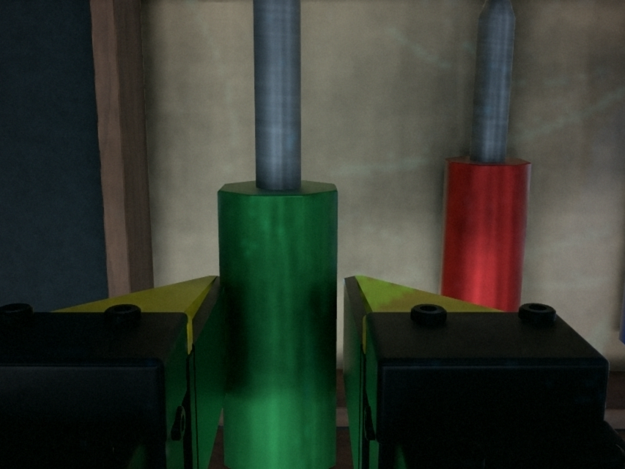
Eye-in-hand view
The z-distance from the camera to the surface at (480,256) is 0.15 m.
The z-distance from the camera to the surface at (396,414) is 0.06 m.
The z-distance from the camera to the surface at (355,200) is 0.17 m.
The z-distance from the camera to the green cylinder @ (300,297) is 0.10 m.
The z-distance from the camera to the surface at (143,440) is 0.06 m.
